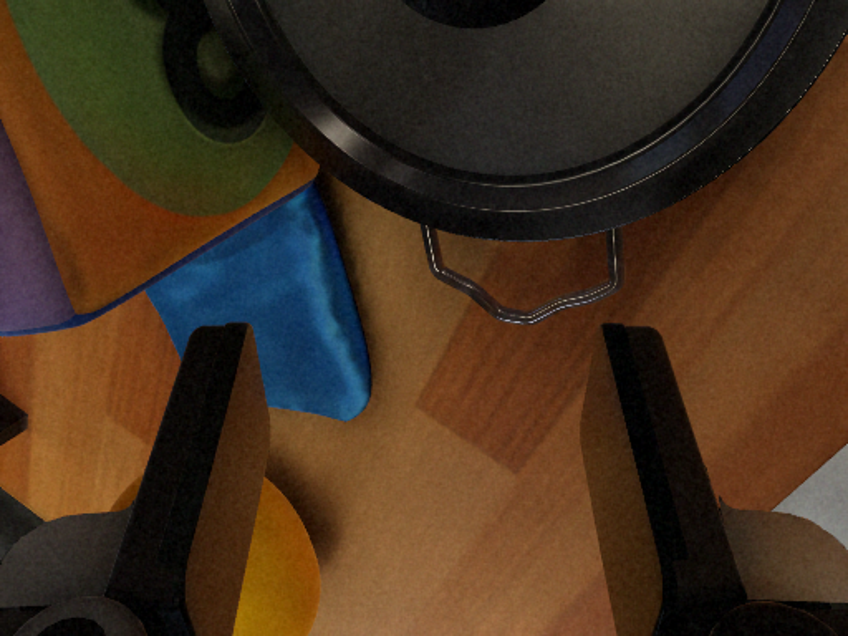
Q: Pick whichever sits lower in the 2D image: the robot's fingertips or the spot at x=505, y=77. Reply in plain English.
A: In the 2D image, the robot's fingertips appear lower than the spot at x=505, y=77.
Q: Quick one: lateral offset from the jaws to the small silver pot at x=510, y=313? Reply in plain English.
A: To be in line with the small silver pot at x=510, y=313, the fingertips should slide 0.015 meters right.
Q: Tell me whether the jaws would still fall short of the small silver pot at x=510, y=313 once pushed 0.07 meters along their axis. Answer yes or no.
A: No.
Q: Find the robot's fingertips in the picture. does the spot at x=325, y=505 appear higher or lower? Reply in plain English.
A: The spot at x=325, y=505 is lower in the picture.
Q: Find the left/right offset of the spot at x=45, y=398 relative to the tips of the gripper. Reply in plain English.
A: I need to move sideways to line up with the spot at x=45, y=398, and the move is 0.132 meters left.
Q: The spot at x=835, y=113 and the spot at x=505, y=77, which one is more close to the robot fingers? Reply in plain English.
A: Considering the spot at x=835, y=113 and the spot at x=505, y=77, the one nearest the gripper tips turns out to be the spot at x=505, y=77.
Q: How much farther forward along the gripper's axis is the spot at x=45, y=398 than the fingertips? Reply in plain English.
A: The forward offset of the spot at x=45, y=398 from the gripper's fingertips along the gripper's pointing direction is 0.121 meters.
